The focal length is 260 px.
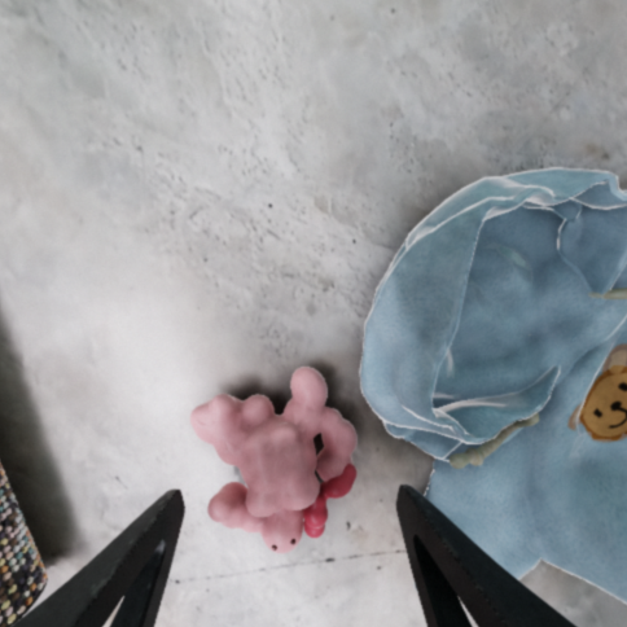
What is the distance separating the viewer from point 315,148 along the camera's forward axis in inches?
4.85

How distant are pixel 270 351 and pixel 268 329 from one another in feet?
0.033

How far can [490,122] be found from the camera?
0.131 metres

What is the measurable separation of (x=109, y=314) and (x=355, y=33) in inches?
6.29

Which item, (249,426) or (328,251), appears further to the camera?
(328,251)

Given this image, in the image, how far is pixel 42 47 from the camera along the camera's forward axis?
0.115 meters

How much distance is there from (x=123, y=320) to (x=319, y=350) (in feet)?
0.289

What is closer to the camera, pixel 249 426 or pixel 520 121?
pixel 249 426

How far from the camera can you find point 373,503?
0.374 feet

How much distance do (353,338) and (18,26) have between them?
7.42 inches

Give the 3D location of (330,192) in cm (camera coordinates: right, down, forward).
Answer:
(0.6, -4.9, 12.2)

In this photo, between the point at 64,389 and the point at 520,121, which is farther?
the point at 520,121

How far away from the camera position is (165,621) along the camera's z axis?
0.100 metres

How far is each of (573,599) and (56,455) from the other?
0.262 m

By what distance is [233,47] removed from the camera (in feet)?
0.403

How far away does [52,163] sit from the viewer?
11.2 cm

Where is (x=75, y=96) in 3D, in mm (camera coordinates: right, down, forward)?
(-101, -87, 115)

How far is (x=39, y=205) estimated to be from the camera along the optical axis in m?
0.110

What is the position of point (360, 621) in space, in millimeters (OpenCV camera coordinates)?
(22, 155, 109)

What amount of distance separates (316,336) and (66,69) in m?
0.152

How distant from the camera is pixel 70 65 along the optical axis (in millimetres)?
116
